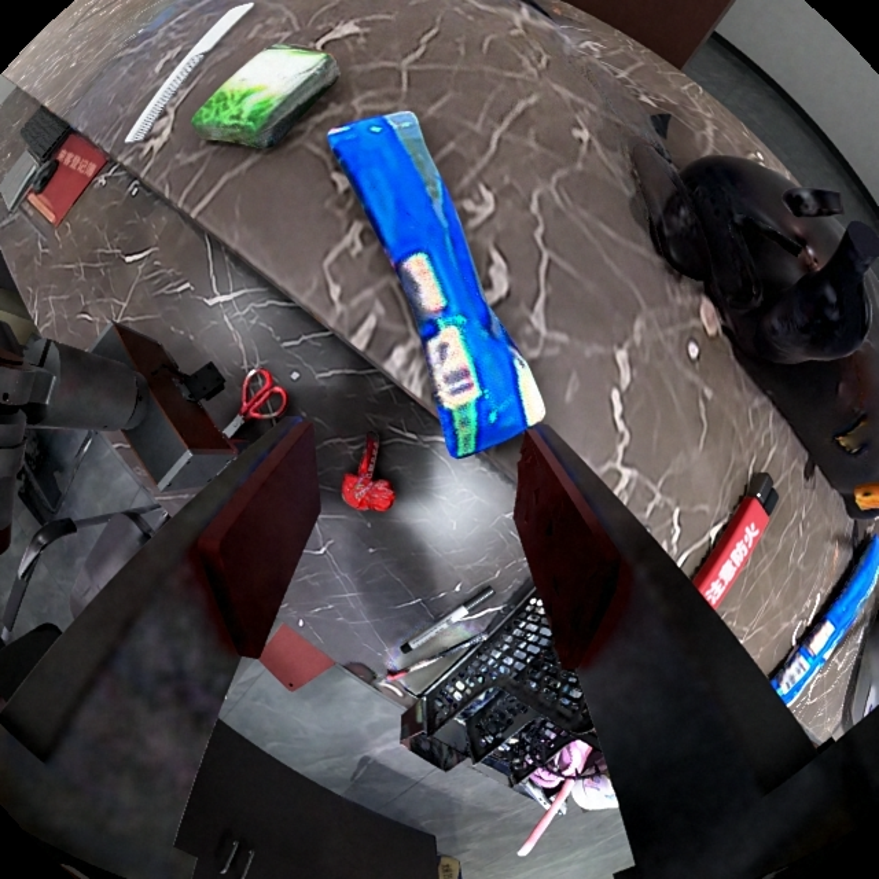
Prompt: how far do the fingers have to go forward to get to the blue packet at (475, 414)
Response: Approximately 6.5 cm.

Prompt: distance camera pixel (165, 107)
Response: Approximately 15.4 cm.

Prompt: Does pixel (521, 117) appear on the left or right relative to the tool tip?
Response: Right.

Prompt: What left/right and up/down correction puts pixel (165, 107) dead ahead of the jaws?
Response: Left by 18.1 cm, up by 19.4 cm.

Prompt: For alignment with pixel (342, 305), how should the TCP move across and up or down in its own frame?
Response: Left by 3.4 cm, up by 3.2 cm.

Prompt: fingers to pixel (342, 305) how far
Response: Approximately 10.5 cm.

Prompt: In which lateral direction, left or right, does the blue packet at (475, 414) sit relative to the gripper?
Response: Right.

